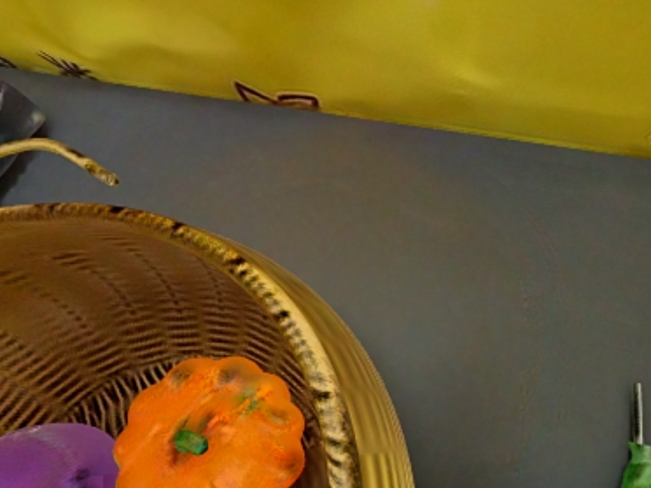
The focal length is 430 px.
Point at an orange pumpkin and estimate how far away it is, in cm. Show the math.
Location: (240, 443)
Opposite edges: (113, 450), (302, 450)
Size in pixels = 302 - 113 = 189 px
Actual size ~ 7.9 cm
Distance from the camera = focal length * actual size / size in pixels = 430 * 7.9 / 189 = 18.0 cm
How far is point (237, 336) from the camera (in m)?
0.244
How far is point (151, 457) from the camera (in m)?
0.175
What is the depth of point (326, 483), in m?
0.224
